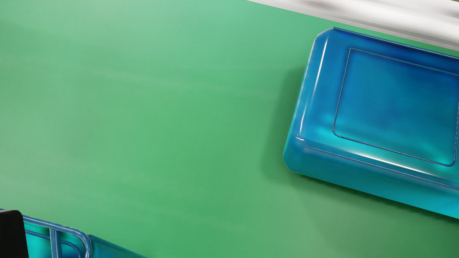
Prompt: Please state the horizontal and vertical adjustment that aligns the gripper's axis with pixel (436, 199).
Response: Right by 11.5 centimeters; down by 6.2 centimeters

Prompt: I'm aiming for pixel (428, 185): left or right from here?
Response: Right

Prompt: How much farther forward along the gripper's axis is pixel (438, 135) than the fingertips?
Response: 15.4 centimeters

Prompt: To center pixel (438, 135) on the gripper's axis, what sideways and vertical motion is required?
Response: Right by 11.3 centimeters; down by 2.5 centimeters

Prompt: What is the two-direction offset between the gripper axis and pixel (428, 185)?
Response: Right by 10.4 centimeters; down by 4.9 centimeters

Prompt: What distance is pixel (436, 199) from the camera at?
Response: 22.9 centimeters

